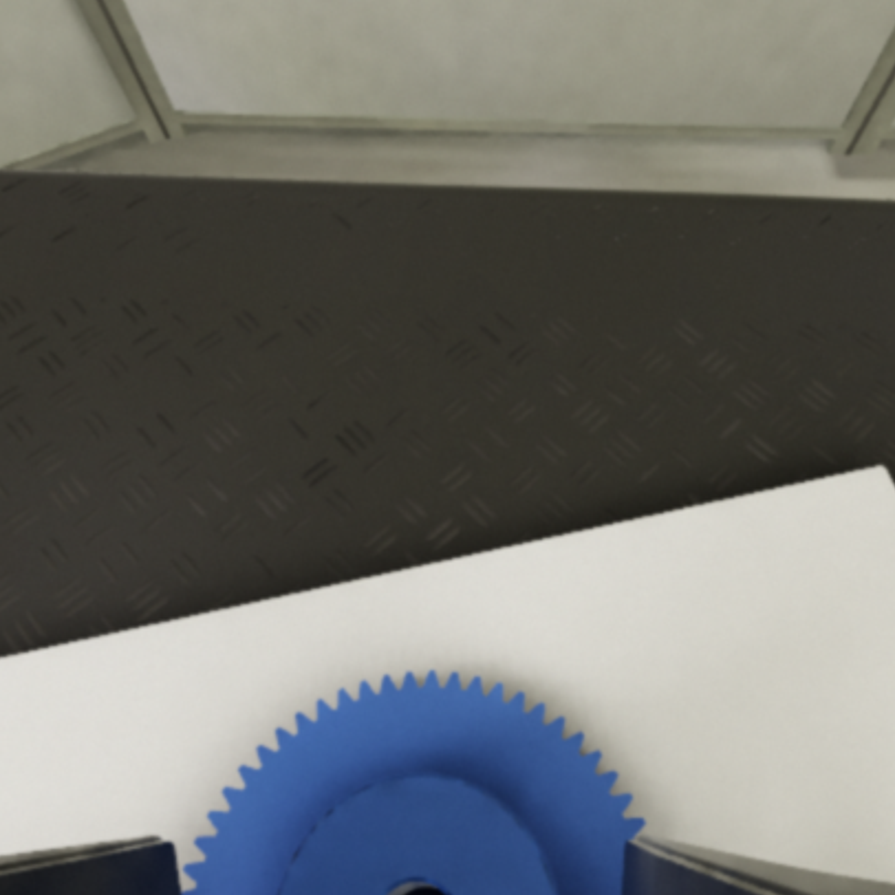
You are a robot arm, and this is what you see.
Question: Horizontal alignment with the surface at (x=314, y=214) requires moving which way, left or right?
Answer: left

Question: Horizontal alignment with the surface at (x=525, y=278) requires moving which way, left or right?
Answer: right

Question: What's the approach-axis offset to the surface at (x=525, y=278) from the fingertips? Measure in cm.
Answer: 10.6

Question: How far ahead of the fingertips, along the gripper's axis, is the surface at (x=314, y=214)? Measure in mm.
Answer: 118

